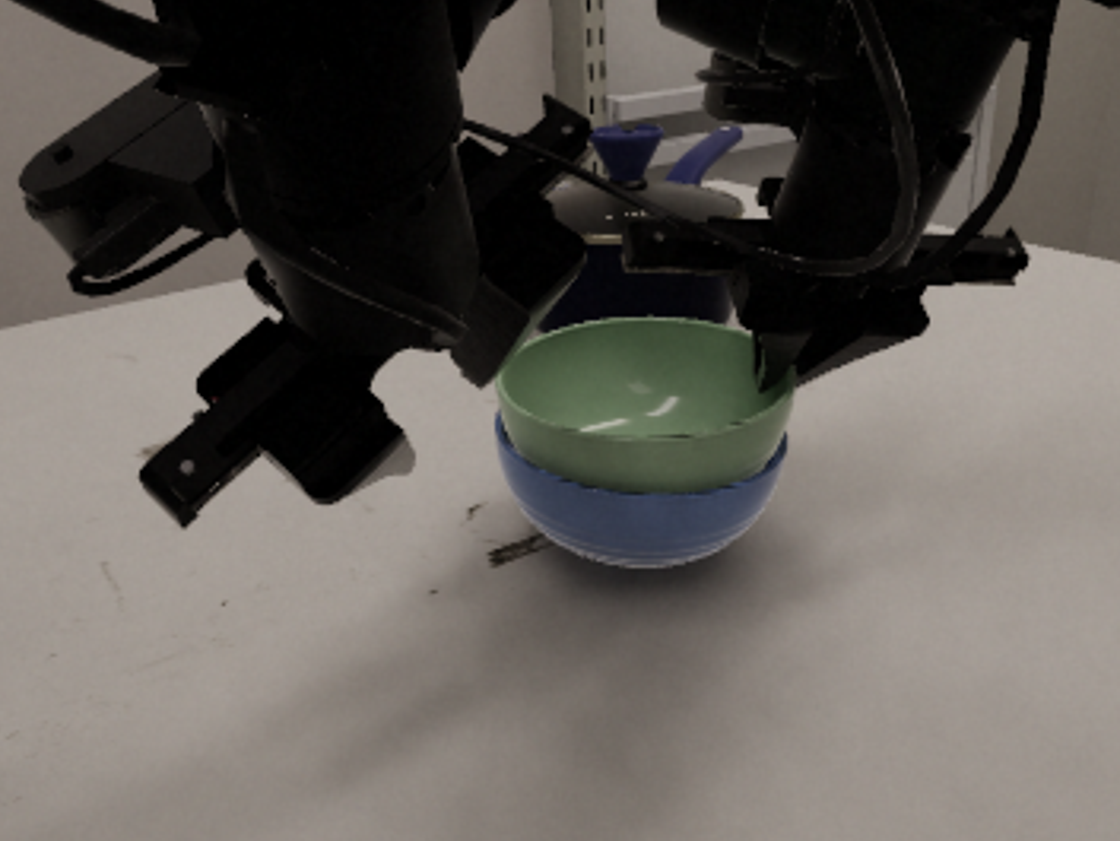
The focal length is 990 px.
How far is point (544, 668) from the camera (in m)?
0.390
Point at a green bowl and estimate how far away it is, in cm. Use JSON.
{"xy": [556, 414], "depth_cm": 48.9}
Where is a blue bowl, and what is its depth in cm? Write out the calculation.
Pixel: (652, 531)
Endpoints: (507, 484), (767, 504)
Apparent size = sqrt((767 - 507)^2 + (504 - 484)^2) = 261 px
Real size: about 11.1 cm
Depth = focal length * real size / apparent size = 990 * 11.1 / 261 = 42.1 cm
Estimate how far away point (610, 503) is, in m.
0.397
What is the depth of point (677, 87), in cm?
162.8
